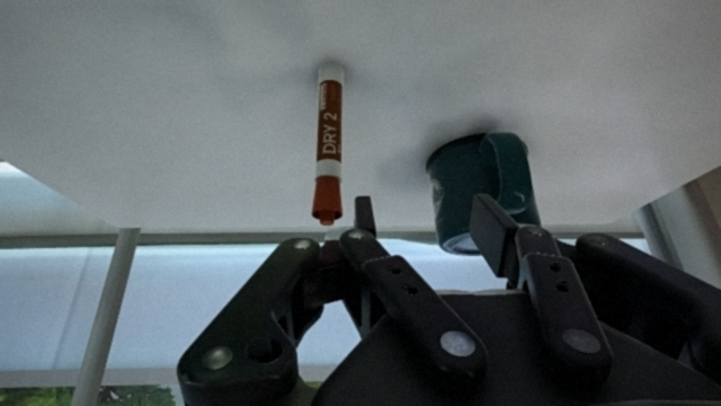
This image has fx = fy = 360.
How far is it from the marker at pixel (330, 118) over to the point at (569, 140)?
10.0 inches
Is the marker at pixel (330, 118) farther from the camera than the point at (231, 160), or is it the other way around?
the point at (231, 160)
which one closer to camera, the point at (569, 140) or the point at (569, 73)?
the point at (569, 73)
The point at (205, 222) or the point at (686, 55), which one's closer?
the point at (686, 55)
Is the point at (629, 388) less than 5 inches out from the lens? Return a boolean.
true
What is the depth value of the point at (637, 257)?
4.3 inches
